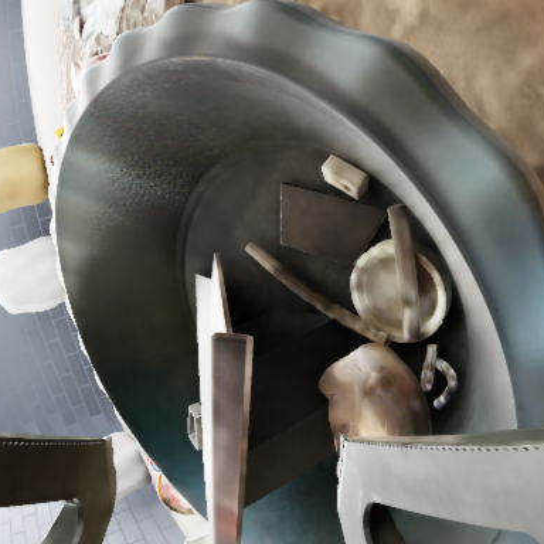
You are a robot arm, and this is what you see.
### Can you confirm the jaws are lined up with the long thin plate near (217,352) to within 4.8 cm?
yes

### How far left/right must the TCP travel to sit in line with point (449,529)? Roughly is fine. Reply in plain English.
Measured left/right from the fingertips, point (449,529) sits 9 cm to the right.

### how should the end effector move to reach the small cream block near (359,179), relative to itself
Roughly is fine. Reply in plain English.
Getting the fingertips onto the small cream block near (359,179) requires moving 5 cm to the right, 8 cm up and 7 cm forward.

### The dark plate near (325,227) — how far ahead of the fingertips along the approach axis? Roughly is fine. Reply in plain English.
Only counting the approach direction, the dark plate near (325,227) is forward of the fingertip plane by 10 cm.

### Left or right: which way must the jaws travel to line up with the dark plate near (325,227)? Reply in plain English.
In this image, the dark plate near (325,227) sits on the gripper's right.

### Give the sideways, vertical and forward/back distances from the fingertips to point (89,119). Roughly is fine. Reply in plain English.
Relative to the jaws and in their own frame, point (89,119) is 7 cm to the left, 12 cm up and 8 cm forward.

### The long thin plate near (217,352) — depth? Roughly is fine. Reply in plain English.
The long thin plate near (217,352) appears at a camera distance of 9 cm.

